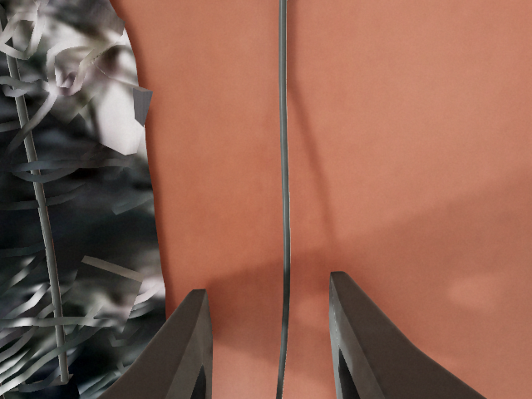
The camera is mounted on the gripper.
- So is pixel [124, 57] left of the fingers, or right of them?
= left
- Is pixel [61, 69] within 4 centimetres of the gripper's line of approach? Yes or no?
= no
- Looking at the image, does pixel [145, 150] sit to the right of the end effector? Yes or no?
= no
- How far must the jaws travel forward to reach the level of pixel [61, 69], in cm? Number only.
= 0.7
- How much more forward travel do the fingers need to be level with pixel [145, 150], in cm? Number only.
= 0.6
